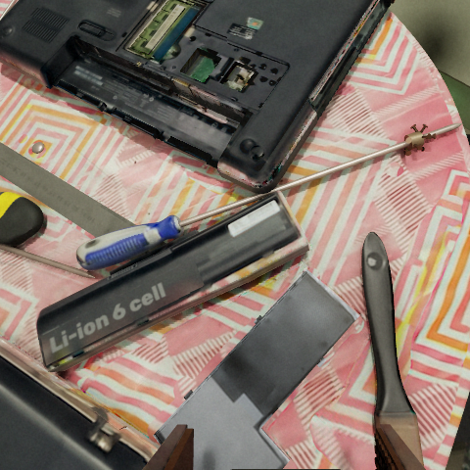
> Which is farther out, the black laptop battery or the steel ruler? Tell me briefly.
The steel ruler sits farther back.
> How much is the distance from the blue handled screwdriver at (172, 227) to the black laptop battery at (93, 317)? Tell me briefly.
Somewhere around 8.4 cm.
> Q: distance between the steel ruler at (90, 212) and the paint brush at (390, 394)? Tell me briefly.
It's about 27.3 cm.
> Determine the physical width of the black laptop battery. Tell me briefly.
Around 5.4 cm, I'd say.
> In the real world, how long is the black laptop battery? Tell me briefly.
I'd say 20.3 cm.
